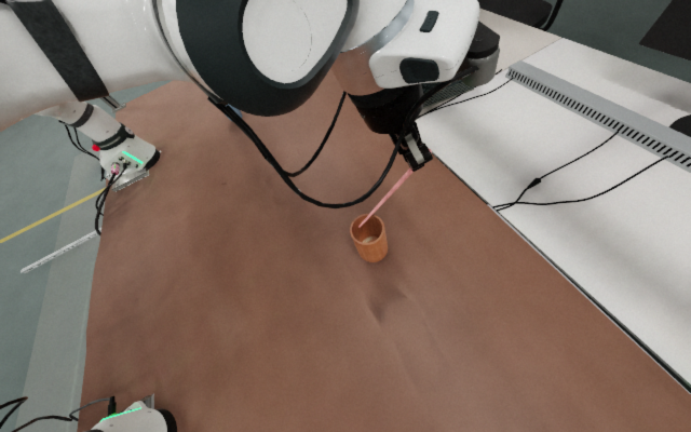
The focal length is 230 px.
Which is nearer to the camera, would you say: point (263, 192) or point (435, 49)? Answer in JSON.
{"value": "point (435, 49)"}
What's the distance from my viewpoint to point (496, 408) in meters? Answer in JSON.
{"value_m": 0.444}
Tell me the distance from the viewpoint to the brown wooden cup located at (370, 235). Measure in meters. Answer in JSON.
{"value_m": 0.656}
